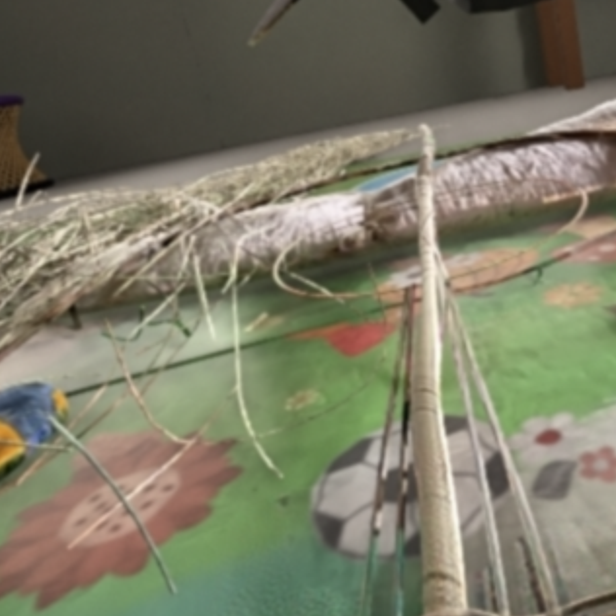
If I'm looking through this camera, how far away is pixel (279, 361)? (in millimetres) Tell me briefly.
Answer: Somewhere near 385 millimeters.
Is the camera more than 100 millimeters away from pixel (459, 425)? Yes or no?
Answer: Yes.
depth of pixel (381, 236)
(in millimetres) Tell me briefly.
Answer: Looks like 503 millimeters.
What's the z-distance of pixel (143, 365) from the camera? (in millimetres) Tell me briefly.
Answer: 443 millimeters from the camera.
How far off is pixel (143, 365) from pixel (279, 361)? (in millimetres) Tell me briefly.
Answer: Straight line: 104 millimeters.
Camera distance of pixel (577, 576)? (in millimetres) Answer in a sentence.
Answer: It's 173 millimeters away.
